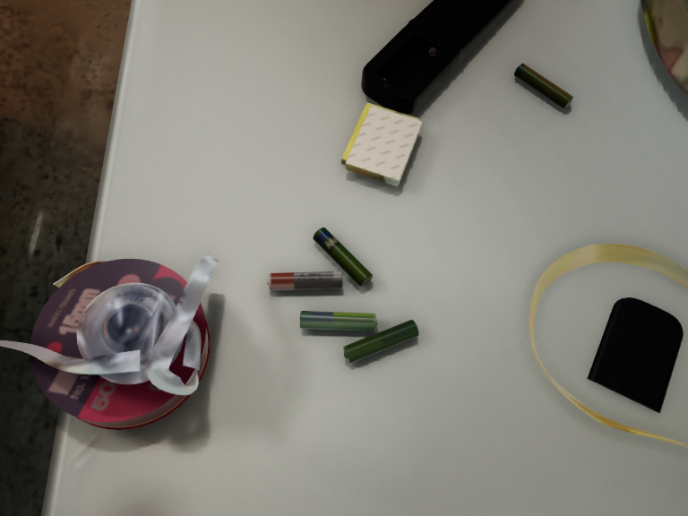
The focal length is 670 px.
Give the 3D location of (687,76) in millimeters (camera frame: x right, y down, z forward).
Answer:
(234, -123, 457)

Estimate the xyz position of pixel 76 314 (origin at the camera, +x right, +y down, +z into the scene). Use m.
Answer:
(-0.145, 0.031, 0.365)

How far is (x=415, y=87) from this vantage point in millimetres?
450

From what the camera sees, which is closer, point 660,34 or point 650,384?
point 650,384

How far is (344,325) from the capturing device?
38.3cm

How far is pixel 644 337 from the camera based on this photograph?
39.3 cm

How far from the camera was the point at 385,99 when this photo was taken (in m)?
0.456

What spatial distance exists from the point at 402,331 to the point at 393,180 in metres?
0.101

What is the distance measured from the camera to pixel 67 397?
345 mm

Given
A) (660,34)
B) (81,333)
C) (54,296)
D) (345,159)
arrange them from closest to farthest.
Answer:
(81,333) < (54,296) < (345,159) < (660,34)

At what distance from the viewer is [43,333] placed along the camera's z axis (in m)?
0.359

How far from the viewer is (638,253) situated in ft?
1.359

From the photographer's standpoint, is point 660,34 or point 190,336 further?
point 660,34

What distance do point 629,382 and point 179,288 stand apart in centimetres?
25.9

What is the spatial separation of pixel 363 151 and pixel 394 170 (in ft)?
0.079

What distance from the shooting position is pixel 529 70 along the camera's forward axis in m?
0.470

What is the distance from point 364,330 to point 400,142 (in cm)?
12.9
